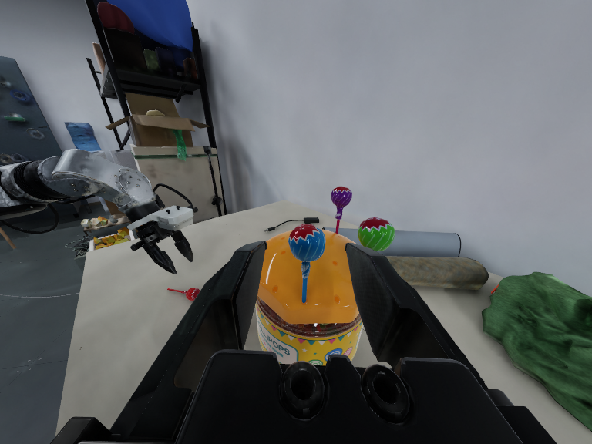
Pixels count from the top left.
what is distance of the blue lollipop at pixel (309, 235) to the camera
0.12 meters
quick check: the purple lollipop at pixel (339, 196) or the green lollipop at pixel (375, 228) closer to cam?
the green lollipop
Checking: how far is the point at (123, 73) from my camera right now?
1.03 meters
Distance from camera to the point at (438, 281) minus distance to the point at (540, 338): what is it?
0.13 meters
I'd like the distance from the camera to the point at (563, 435).
0.22 meters
I'm wondering how far the green lollipop at pixel (375, 228) is from the blue lollipop at pixel (309, 235).
0.05 meters
